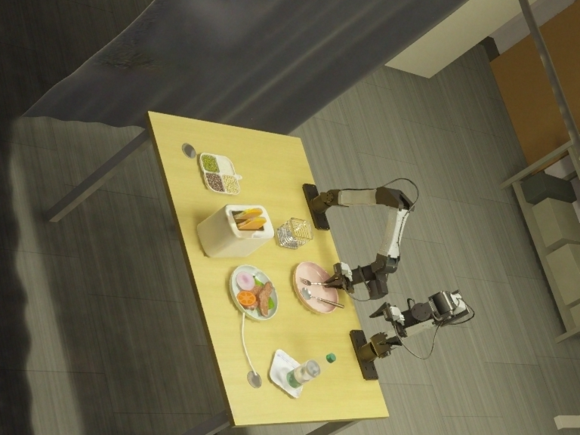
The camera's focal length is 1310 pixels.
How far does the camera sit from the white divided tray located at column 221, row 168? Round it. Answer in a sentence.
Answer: The z-distance from the camera to the white divided tray located at column 221, row 168 is 4.8 meters.
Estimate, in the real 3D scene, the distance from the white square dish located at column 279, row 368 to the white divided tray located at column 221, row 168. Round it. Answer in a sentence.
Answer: The estimated distance from the white divided tray located at column 221, row 168 to the white square dish located at column 279, row 368 is 0.8 meters.
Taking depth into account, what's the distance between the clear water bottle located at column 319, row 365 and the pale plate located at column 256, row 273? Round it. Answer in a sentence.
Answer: The segment joining the clear water bottle located at column 319, row 365 and the pale plate located at column 256, row 273 has a length of 0.4 meters.
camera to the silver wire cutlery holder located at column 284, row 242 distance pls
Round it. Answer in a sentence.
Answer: In this image, the depth of the silver wire cutlery holder located at column 284, row 242 is roughly 4.8 meters.
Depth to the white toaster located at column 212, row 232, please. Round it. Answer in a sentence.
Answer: Judging by eye, the white toaster located at column 212, row 232 is 4.5 meters from the camera.
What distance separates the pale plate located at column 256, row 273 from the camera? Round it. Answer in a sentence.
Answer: The pale plate located at column 256, row 273 is at a depth of 4.6 meters.
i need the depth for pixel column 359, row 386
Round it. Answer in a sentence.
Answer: The camera is separated from pixel column 359, row 386 by 4.7 meters.
